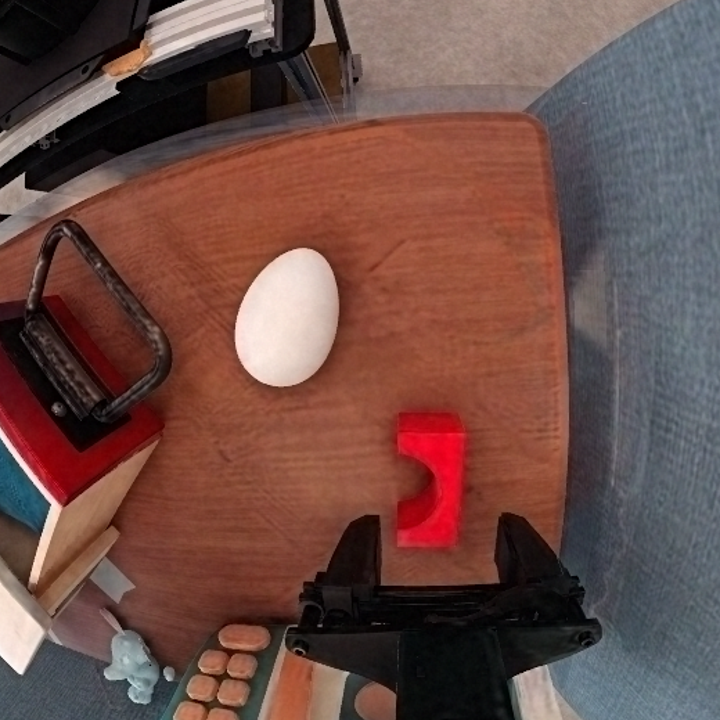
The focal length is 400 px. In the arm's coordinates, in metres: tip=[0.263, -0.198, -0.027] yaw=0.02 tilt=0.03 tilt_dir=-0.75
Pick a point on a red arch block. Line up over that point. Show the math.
Red arch block: pixel (417, 524)
Going straight down, the gripper lands at: (436, 520)
Gap right in the image: about -0.009 m
Gap up in the image: about -0.003 m
Image right, in the arm's axes = (cos(yaw), sin(yaw)) = (cos(0.02), sin(0.02)) = (1.000, 0.020)
Image up, in the arm's axes = (-sin(yaw), cos(yaw)) = (-0.020, 1.000)
Move = gap right * image right + gap up * image up = -0.009 * (1.000, 0.020) + (-0.003) * (-0.020, 1.000) = (-0.009, -0.003) m
Target = tip + move = (0.263, -0.198) + (-0.009, -0.003) = (0.254, -0.201) m
Distance to move = sqrt((-0.009)^2 + (-0.003)^2) = 0.009 m
Lined up already (within 0.02 m)? 0.009 < 0.02, so yes
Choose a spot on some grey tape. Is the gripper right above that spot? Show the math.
Grey tape: pixel (103, 569)
Going straight down, the gripper lands at: (436, 520)
Gap right in the image: about -0.249 m
Gap up in the image: about -0.089 m
Image right, in the arm's axes = (cos(yaw), sin(yaw)) = (cos(0.02), sin(0.02)) = (1.000, 0.020)
Image up, in the arm's axes = (-sin(yaw), cos(yaw)) = (-0.020, 1.000)
Move = gap right * image right + gap up * image up = -0.249 * (1.000, 0.020) + (-0.089) * (-0.020, 1.000) = (-0.247, -0.094) m
Target = tip + move = (0.263, -0.198) + (-0.247, -0.094) = (0.016, -0.292) m
Distance to move = sqrt((-0.247)^2 + (-0.094)^2) = 0.264 m
Lined up (within 0.02 m)? 0.264 >= 0.02, so no
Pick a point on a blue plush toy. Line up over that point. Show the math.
Blue plush toy: pixel (125, 651)
Going straight down, the gripper lands at: (436, 520)
Gap right in the image: about -0.244 m
Gap up in the image: about -0.158 m
Image right, in the arm's axes = (cos(yaw), sin(yaw)) = (cos(0.02), sin(0.02)) = (1.000, 0.020)
Image up, in the arm's axes = (-sin(yaw), cos(yaw)) = (-0.020, 1.000)
Move = gap right * image right + gap up * image up = -0.244 * (1.000, 0.020) + (-0.158) * (-0.020, 1.000) = (-0.241, -0.163) m
Target = tip + move = (0.263, -0.198) + (-0.241, -0.163) = (0.022, -0.361) m
Distance to move = sqrt((-0.241)^2 + (-0.163)^2) = 0.291 m
Lined up already (within 0.02 m)? 0.291 >= 0.02, so no
